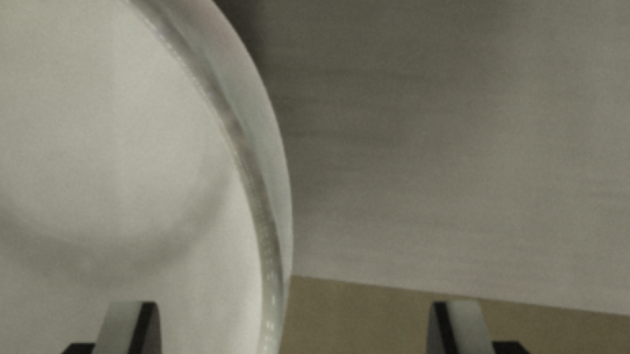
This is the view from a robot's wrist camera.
Between point column 150, row 315 and point column 299, row 254, the one that lies farther from the camera is point column 299, row 254.
Relative to the camera, point column 391, row 30 sits at a depth of 9.1 inches.
In camera coordinates, point column 538, row 213 has a depth of 9.4 inches.
The estimated depth of point column 317, row 48 from the camera is 9.3 inches.
The distance of point column 150, row 315 from point column 391, row 30 is about 4.1 inches.
